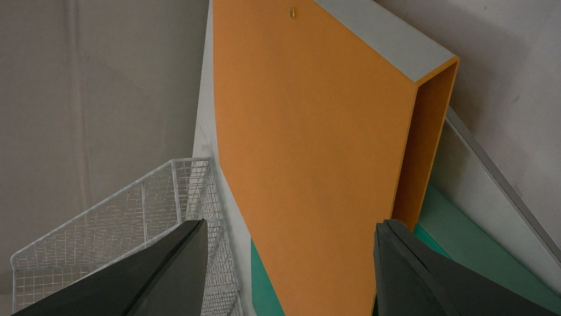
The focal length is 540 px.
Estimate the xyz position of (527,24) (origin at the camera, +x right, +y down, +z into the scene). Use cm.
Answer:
(8.2, -4.4, 17.9)

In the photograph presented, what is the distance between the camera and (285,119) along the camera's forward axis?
320 millimetres

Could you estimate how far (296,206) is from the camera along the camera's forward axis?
12.74 inches

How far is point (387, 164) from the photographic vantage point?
20.8cm

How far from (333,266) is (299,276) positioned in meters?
0.07

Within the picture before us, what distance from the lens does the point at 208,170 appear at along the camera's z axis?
2.217ft

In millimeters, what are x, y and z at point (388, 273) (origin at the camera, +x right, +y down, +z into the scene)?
(26, 28, 130)

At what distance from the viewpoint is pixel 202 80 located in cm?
67.4

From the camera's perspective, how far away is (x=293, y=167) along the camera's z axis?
31.7 centimetres

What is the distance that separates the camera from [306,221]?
31.0cm

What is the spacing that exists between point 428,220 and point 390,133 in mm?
43

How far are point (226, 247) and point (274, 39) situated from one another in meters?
0.34

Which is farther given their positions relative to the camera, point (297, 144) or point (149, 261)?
point (297, 144)

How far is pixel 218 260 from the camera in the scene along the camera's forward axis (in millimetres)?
656

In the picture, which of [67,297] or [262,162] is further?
[262,162]

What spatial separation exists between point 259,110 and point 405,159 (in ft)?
0.54
